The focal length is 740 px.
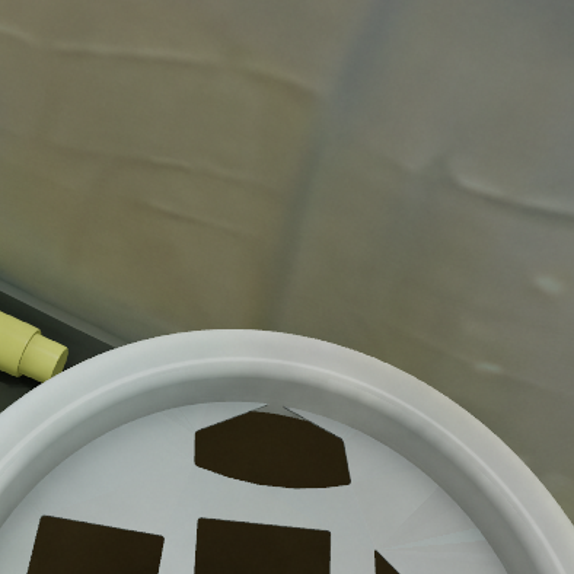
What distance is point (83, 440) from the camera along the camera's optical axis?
197 millimetres

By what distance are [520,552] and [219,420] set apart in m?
0.09

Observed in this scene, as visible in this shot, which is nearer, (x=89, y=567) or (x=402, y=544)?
(x=402, y=544)

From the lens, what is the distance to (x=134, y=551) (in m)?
0.34

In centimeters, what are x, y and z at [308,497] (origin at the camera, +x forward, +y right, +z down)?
(20.2, 0.6, 5.8)

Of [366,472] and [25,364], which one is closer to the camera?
[366,472]

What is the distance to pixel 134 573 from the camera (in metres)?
0.37

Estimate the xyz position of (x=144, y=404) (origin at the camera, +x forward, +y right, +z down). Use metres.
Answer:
(0.204, -0.040, 0.033)

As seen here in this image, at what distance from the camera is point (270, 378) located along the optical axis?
21.1 centimetres

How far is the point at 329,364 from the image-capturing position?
213 millimetres

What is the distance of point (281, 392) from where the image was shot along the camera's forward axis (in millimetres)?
215

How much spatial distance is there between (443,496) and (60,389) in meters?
0.11

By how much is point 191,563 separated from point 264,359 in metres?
0.06

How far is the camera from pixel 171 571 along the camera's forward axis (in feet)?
0.60

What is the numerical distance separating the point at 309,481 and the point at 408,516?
84 millimetres

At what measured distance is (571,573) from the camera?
7.46 inches

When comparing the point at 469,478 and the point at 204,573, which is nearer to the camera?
the point at 469,478
